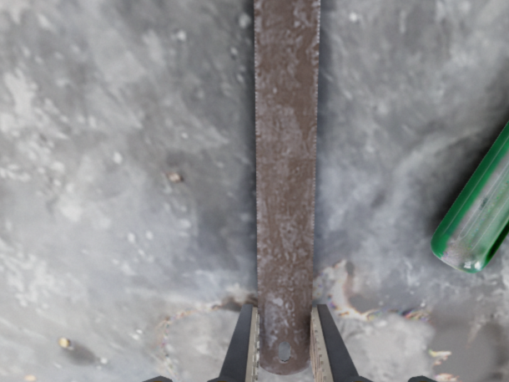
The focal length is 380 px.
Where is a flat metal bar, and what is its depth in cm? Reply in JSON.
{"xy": [284, 150], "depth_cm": 15.7}
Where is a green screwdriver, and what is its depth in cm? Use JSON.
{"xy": [467, 237], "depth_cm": 15.6}
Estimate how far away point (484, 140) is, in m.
0.168
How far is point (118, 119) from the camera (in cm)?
16.5
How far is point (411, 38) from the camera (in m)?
0.156
